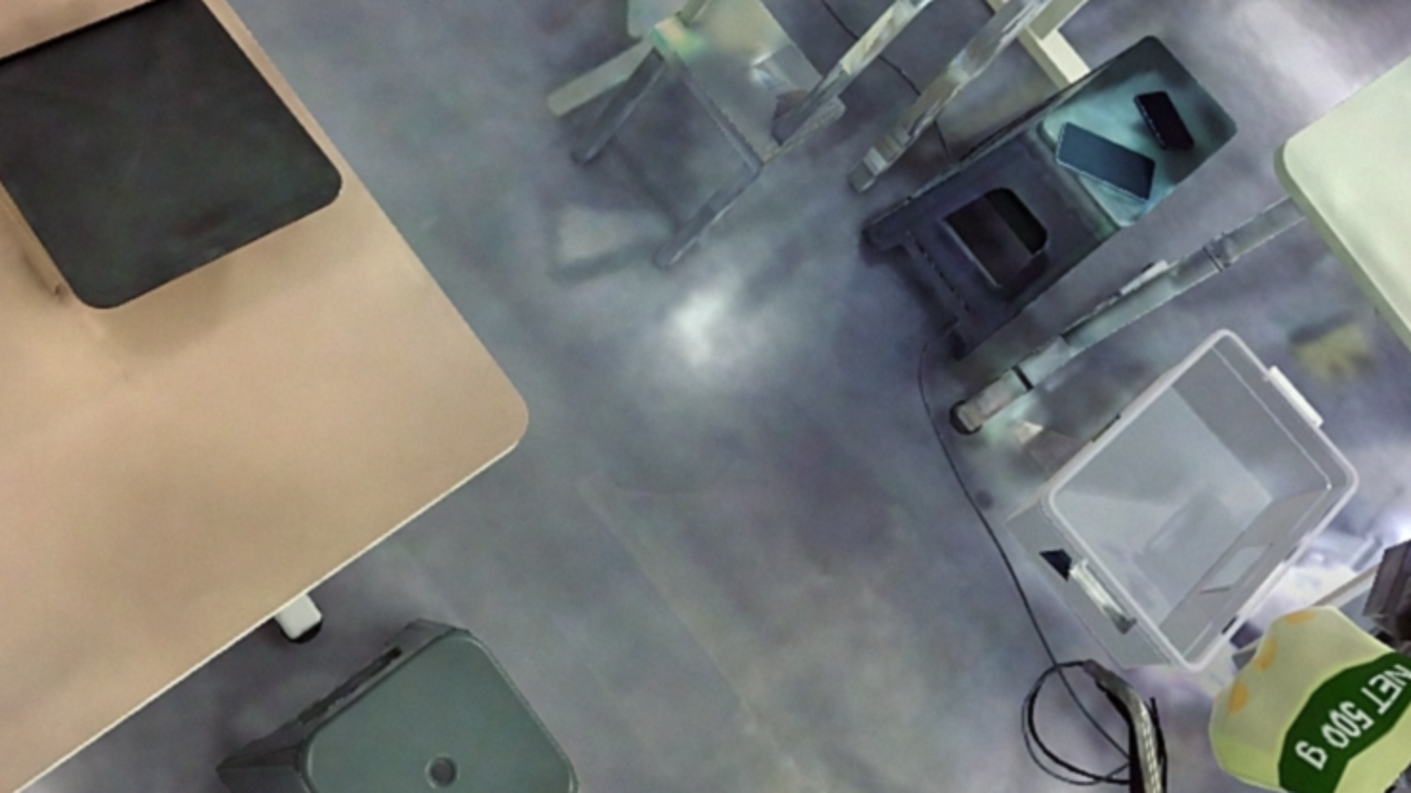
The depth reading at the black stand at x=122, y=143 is 1.1 meters.
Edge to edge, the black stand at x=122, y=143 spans 0.2 meters.
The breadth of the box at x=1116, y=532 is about 0.4 meters.
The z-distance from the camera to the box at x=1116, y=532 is 2.4 meters.
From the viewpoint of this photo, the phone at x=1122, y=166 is 2.0 meters away.
